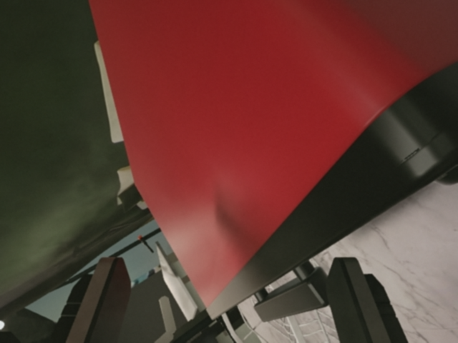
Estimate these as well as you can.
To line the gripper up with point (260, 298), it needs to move 2.6 cm to the right.
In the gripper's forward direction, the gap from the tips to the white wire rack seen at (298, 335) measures 12.1 cm.
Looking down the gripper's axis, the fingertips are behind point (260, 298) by 6.6 cm.
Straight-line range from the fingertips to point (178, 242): 17.4 cm.
